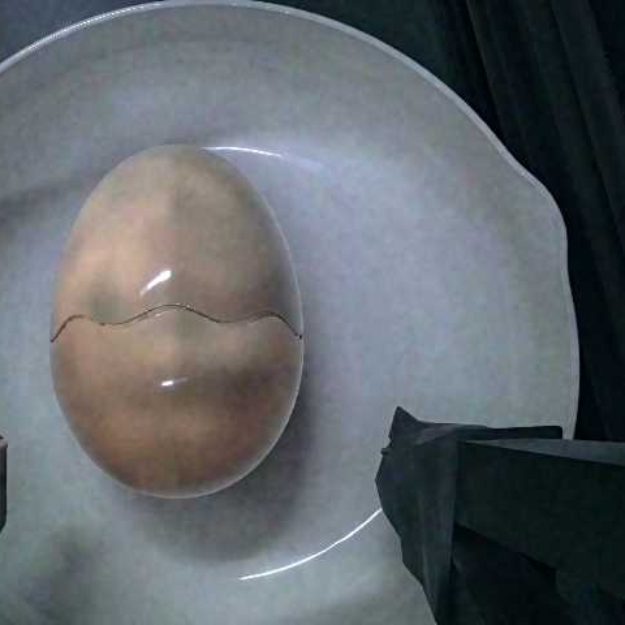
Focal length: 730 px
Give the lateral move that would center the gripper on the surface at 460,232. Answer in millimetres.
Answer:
49 mm right.
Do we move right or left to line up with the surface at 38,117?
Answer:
Left.
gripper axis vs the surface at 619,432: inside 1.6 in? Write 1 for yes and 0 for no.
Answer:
0
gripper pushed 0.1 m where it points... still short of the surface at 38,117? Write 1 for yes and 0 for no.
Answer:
0
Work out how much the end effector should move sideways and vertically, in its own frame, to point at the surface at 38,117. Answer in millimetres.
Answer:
31 mm left / 48 mm up.
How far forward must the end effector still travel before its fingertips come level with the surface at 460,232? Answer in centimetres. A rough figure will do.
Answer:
Approx. 4 cm.
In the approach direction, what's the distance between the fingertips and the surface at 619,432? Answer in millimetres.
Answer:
Approx. 15 mm.
